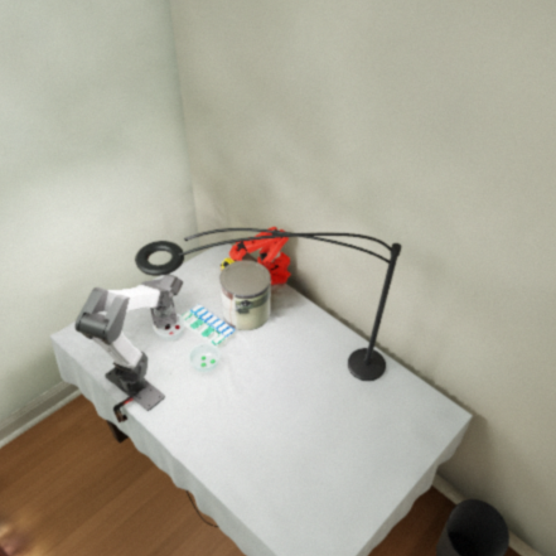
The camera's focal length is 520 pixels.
point-to-point distance the large can at (x=249, y=312)–point (x=197, y=390): 1 foot.
point (x=35, y=131) distance to camera: 6 feet.
the large can at (x=249, y=312) camera distance: 6 feet.
